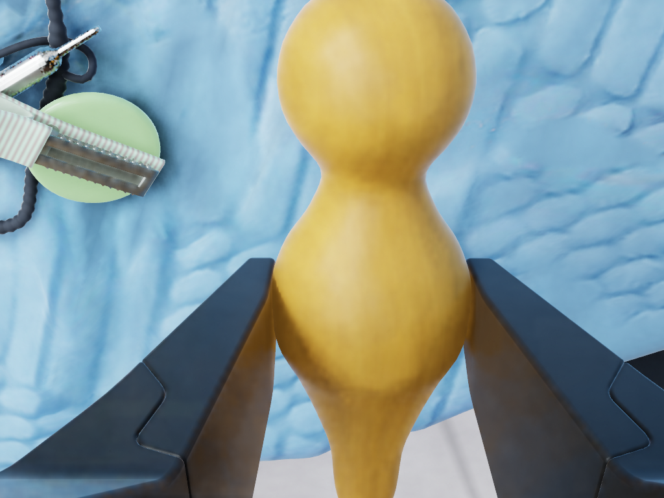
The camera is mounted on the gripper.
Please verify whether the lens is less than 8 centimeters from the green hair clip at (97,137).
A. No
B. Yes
A
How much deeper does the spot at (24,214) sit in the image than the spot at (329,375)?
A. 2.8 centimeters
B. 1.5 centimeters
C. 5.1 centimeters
C
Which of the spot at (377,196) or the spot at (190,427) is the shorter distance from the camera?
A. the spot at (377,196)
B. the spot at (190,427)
B
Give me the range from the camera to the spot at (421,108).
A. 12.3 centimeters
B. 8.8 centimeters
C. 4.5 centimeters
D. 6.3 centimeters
B
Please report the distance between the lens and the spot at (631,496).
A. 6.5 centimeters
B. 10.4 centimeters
A
